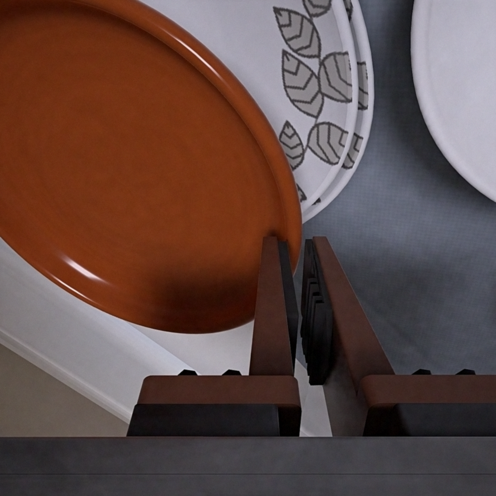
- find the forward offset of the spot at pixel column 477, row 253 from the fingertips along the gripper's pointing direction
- 6.1 cm
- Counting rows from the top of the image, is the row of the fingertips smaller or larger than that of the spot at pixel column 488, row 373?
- smaller
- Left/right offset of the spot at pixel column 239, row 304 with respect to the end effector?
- 1.8 cm to the left
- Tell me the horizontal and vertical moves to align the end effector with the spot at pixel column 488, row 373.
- 13.2 cm to the right; 12.0 cm down
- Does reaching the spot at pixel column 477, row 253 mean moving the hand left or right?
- right
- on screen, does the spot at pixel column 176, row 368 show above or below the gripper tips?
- below
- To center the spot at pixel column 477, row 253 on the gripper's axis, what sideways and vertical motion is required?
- 9.6 cm to the right; 2.9 cm down
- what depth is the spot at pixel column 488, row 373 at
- 25.5 cm
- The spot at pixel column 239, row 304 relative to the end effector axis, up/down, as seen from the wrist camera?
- 3.1 cm down
